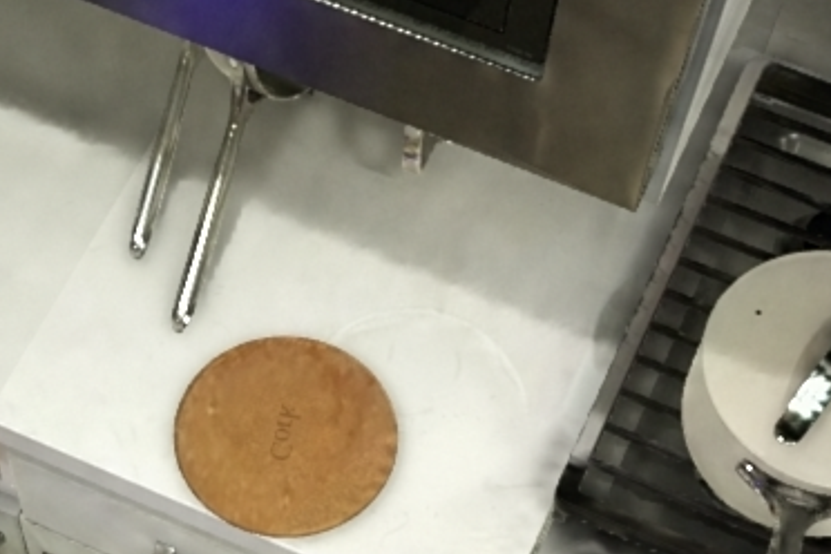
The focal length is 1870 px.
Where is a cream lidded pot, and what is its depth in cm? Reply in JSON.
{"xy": [740, 467], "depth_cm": 138.2}
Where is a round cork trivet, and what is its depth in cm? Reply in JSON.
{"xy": [244, 438], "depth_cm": 153.5}
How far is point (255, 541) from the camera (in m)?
1.52
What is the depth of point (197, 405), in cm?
154.7
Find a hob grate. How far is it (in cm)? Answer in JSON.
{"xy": [700, 195], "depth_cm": 159.6}
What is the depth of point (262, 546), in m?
1.52
